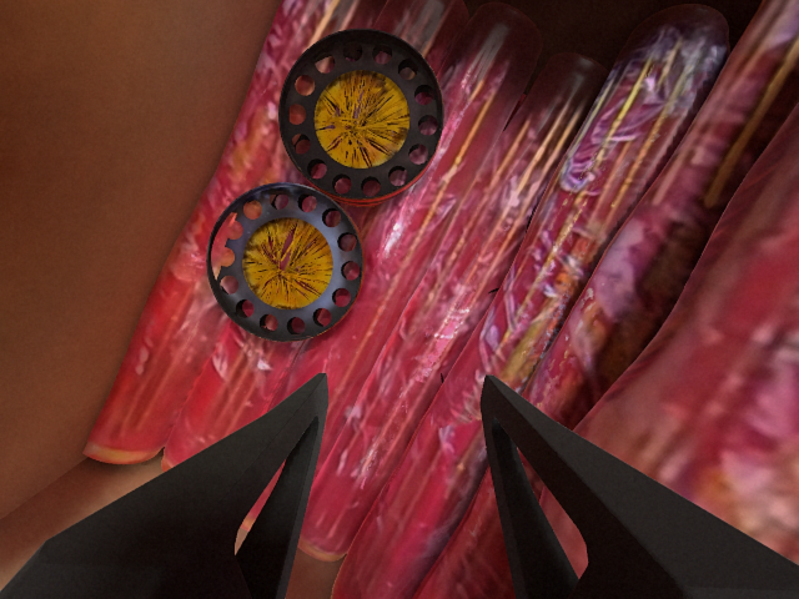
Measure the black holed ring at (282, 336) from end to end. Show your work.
True size ~ 16.9 cm
Endpoints: (228, 205), (342, 319)
Apparent size = sqrt((342 - 228)**2 + (319 - 205)**2) = 161 px
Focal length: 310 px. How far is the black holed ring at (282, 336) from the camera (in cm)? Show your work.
Distance from the camera = focal length * true size / apparent size = 310 * 16.9 / 161 = 32.5 cm
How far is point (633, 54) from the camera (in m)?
0.289
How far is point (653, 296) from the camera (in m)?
0.210
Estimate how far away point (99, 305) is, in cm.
26.9
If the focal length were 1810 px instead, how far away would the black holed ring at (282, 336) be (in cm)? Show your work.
Distance from the camera = focal length * true size / apparent size = 1810 * 16.9 / 161 = 190.0 cm
